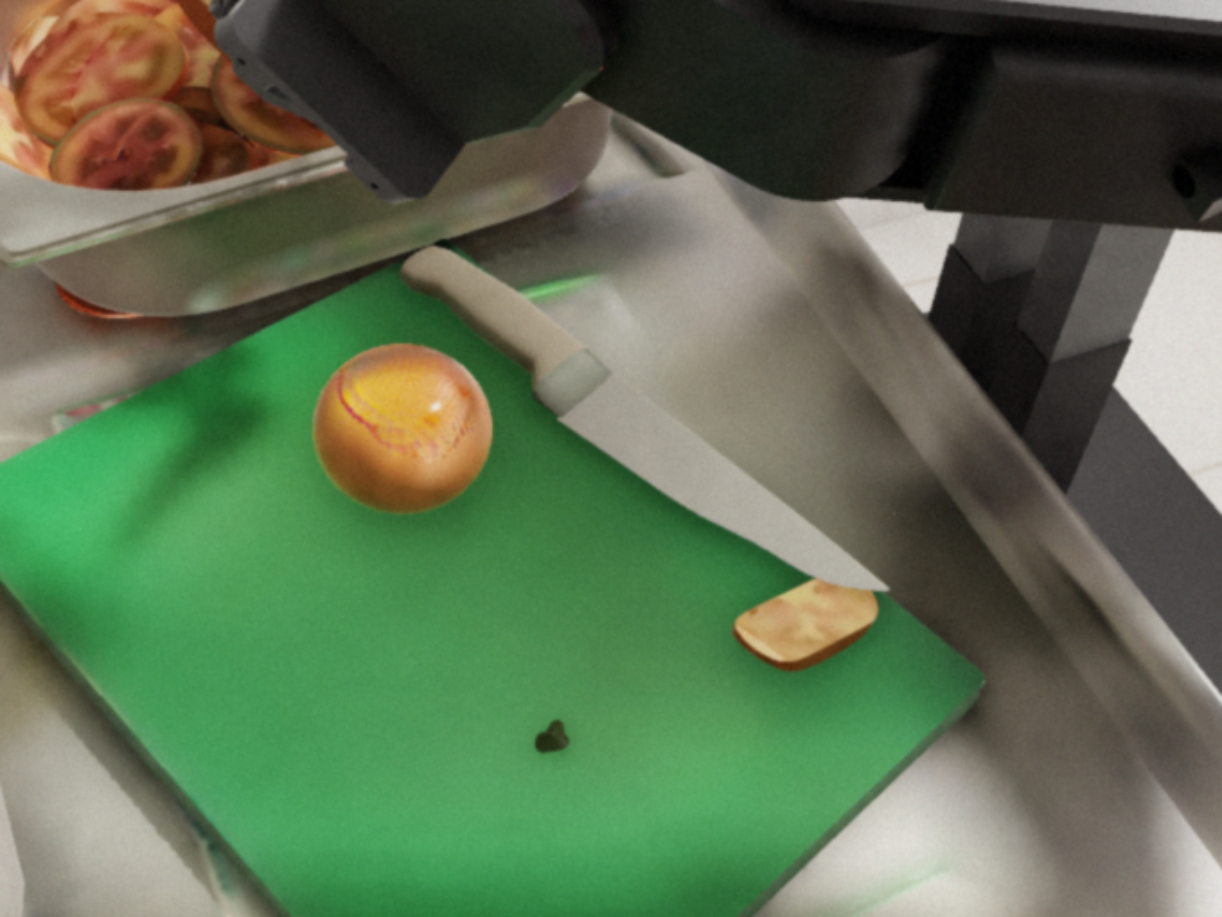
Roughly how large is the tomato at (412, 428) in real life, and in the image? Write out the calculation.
Actual span ≈ 6.7 cm
Opposite edges: (312, 428), (491, 428)
Apparent span = 491 − 312 = 179 px
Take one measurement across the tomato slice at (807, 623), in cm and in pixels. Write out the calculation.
Actual span ≈ 3.0 cm
Opposite edges: (790, 589), (825, 659)
Apparent span = √((825 − 790)² + (659 − 589)²) = 78 px
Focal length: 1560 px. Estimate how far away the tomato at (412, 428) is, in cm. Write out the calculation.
Distance = focal length × actual span / apparent span = 1560 × 6.7 / 179 = 58.4 cm
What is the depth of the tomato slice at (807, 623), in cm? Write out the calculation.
Distance = focal length × actual span / apparent span = 1560 × 3.0 / 78 = 60.0 cm
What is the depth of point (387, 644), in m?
0.58
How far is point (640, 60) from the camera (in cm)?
34.6
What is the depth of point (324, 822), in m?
0.53
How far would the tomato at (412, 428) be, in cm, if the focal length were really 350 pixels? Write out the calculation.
Distance = focal length × actual span / apparent span = 350 × 6.7 / 179 = 13.1 cm
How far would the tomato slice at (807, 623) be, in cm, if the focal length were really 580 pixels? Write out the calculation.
Distance = focal length × actual span / apparent span = 580 × 3.0 / 78 = 22.3 cm
